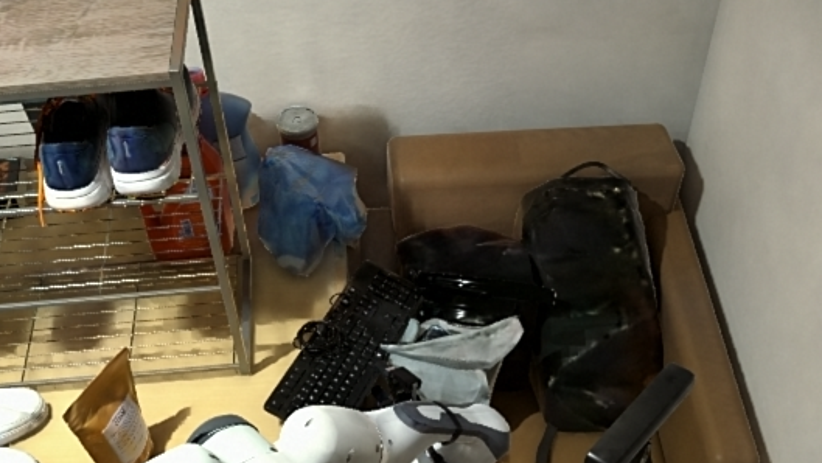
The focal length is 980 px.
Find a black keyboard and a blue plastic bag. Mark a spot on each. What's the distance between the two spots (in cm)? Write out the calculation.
Black keyboard: pixel (347, 351), depth: about 175.5 cm
Blue plastic bag: pixel (300, 215), depth: about 186.4 cm
Difference across the image: about 27.8 cm
Depth difference = 186.4 - 175.5 = 10.9 cm
Distance = sqrt(difference across the image^2 + depth difference^2) = sqrt(27.8^2 + 10.9^2) = 29.9 cm
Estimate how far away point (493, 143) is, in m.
2.01
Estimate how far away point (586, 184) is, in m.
1.85
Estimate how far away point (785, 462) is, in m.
1.63
